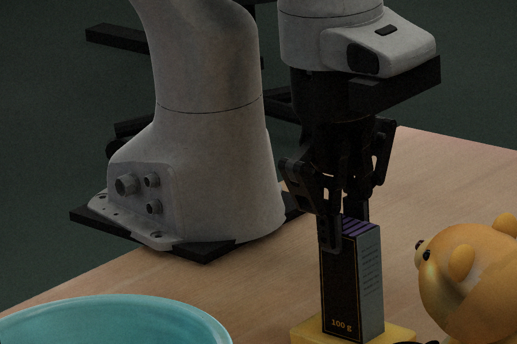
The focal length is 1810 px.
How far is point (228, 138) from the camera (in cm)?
182.7
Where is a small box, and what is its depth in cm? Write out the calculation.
Pixel: (345, 292)
Edge pixels: (348, 216), (353, 342)
Span in the image = sqrt((353 - 348)^2 + (342 - 216)^2) = 126 px
Physical span ≈ 11.1 cm
Distance from the camera = focal length * physical span / span in the image = 1810 * 11.1 / 126 = 159.5 cm
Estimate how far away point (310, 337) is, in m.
1.604
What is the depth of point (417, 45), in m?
1.458
